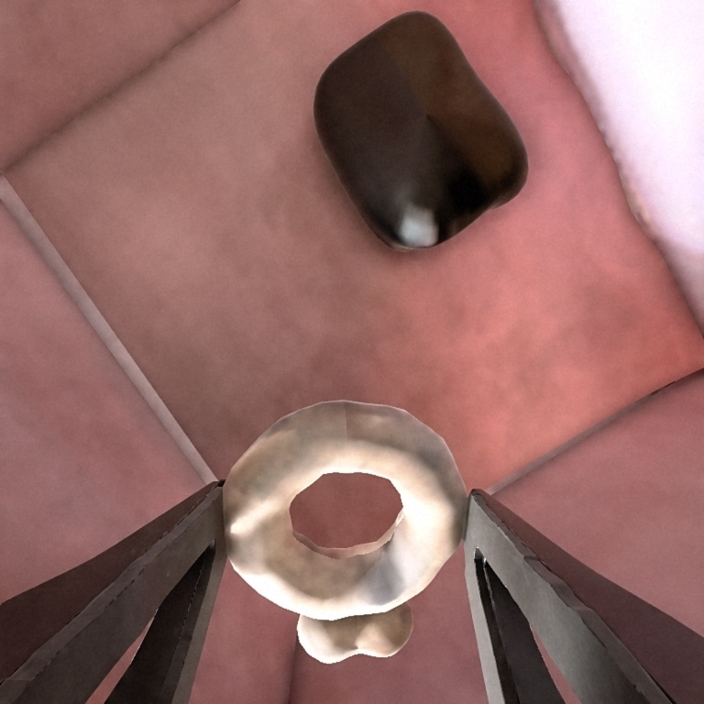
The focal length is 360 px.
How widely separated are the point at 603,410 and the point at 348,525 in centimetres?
16.6

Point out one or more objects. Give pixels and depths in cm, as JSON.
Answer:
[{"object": "cream ring", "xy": [390, 440], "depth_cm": 8.0}, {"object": "dark rounded block", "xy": [391, 125], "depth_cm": 15.1}]

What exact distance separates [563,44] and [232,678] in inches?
13.15

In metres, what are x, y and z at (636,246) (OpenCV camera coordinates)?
(0.157, -0.058, 0.200)

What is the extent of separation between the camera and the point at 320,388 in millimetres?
208

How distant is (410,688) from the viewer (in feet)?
0.48

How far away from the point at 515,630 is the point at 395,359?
0.14m

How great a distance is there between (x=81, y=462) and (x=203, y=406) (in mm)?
67

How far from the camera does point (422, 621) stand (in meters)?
0.17

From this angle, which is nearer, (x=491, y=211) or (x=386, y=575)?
(x=386, y=575)

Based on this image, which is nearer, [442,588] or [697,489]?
[697,489]

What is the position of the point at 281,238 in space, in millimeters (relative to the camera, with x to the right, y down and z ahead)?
(-38, -62, 198)

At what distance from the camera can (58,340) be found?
0.17 m

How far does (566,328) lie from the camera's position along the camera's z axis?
0.21m

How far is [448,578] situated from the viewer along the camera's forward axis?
0.18m

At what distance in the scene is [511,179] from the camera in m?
0.16

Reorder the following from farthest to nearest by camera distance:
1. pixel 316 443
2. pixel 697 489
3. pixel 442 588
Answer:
1. pixel 442 588
2. pixel 697 489
3. pixel 316 443

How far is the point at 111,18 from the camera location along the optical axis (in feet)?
0.53
